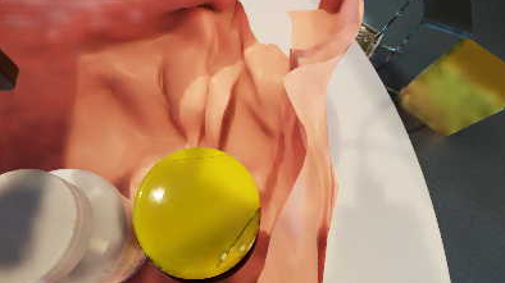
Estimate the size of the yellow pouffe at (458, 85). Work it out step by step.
True size ≈ 36.4 cm
Endpoints: (434, 61), (488, 116)
Size in pixels = √((488 − 434)² + (116 − 61)²) = 77 px
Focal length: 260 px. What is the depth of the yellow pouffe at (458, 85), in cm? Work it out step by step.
Distance = focal length × true size ÷ size in pixels = 260 × 36.4 ÷ 77 = 122.9 cm
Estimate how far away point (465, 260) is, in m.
1.243
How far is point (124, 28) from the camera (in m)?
0.164
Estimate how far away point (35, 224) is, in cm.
8.3
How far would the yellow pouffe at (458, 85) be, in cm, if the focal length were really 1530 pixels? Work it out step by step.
Distance = focal length × true size ÷ size in pixels = 1530 × 36.4 ÷ 77 = 723.3 cm
